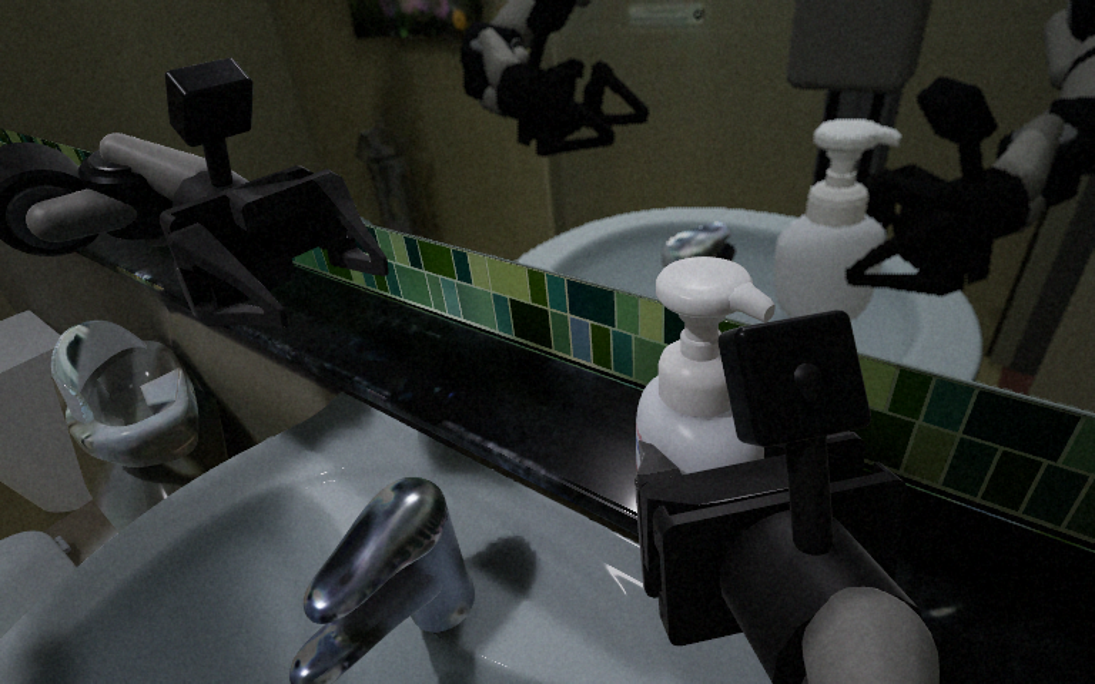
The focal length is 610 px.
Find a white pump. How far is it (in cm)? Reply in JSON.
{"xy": [686, 371], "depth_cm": 29.8}
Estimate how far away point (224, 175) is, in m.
0.402
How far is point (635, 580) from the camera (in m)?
0.446
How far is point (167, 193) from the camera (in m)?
0.424
